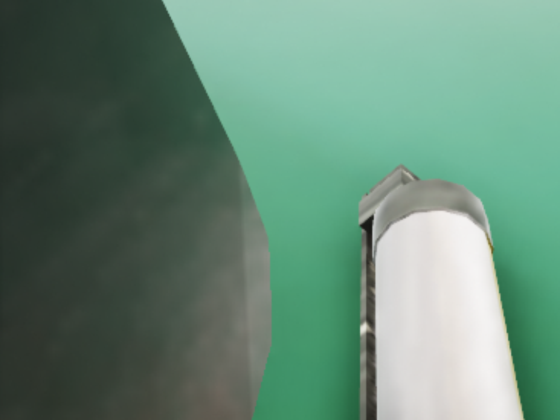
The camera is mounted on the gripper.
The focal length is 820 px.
What 3D move, in the hand's own frame, puts the fingertips on the point at 368,367?
Left by 0.013 m, then down by 0.018 m, then forward by 0.014 m

Tell me the gap between the fingertips and the point at 365,394.
0.025 m

State the distance between the gripper fingertips and the point at 438,344.
0.012 m

